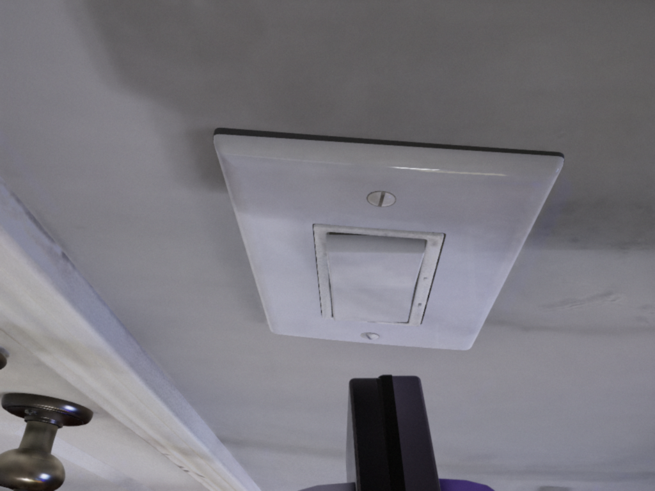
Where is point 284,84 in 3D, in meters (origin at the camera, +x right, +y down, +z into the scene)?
(-0.009, -0.033, 0.137)

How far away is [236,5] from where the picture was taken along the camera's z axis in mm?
120

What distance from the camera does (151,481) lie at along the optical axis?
0.850 metres

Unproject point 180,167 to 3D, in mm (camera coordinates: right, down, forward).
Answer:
(-38, -20, 170)

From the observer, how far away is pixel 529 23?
0.381 ft

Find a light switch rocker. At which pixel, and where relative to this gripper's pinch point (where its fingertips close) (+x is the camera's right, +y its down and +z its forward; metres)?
[378,281], offset (0.005, -0.020, 0.066)

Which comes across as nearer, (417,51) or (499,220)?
(417,51)

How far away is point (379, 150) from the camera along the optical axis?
14.9 centimetres

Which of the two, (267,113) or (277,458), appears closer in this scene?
(267,113)

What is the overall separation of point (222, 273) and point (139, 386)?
5.00 inches

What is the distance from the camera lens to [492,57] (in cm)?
12.4

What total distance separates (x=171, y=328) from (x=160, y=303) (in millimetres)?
28

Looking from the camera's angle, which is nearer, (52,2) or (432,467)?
(432,467)

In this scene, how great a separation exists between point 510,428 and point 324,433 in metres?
0.124

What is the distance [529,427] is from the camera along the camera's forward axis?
0.363 metres

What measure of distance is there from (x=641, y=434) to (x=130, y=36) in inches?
13.19

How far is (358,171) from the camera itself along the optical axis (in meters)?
0.151

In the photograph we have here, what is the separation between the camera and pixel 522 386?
30.0 centimetres
